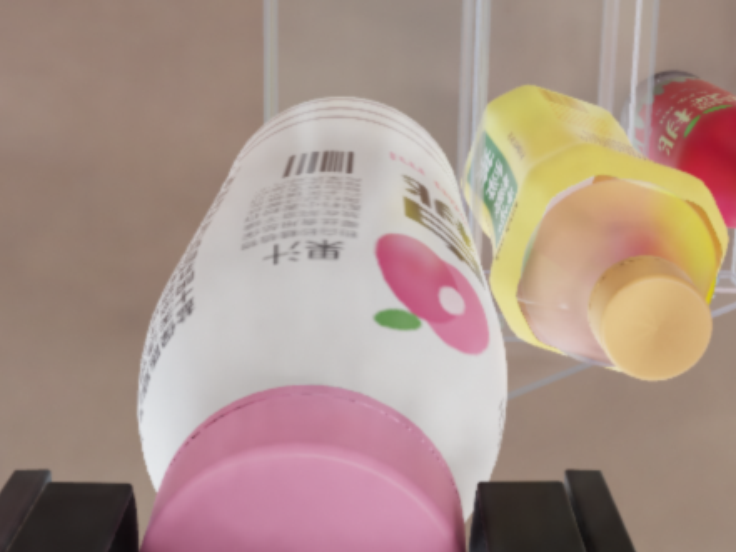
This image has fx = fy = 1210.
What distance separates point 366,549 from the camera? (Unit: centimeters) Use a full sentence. From where the picture was taken, point 366,549 is about 13.7cm away.
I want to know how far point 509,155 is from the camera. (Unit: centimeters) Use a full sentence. The depth of point 509,155 is 43.0cm.
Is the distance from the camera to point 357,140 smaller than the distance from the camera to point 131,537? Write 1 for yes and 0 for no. 0
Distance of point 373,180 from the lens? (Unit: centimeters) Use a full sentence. In camera coordinates, point 373,180 has a depth of 21.6cm.
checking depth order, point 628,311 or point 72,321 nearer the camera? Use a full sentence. The nearer to the camera, of point 628,311 and point 72,321, is point 628,311.
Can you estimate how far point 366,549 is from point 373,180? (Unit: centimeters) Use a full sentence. Point 366,549 lies at a distance from point 373,180 of about 9.2cm.
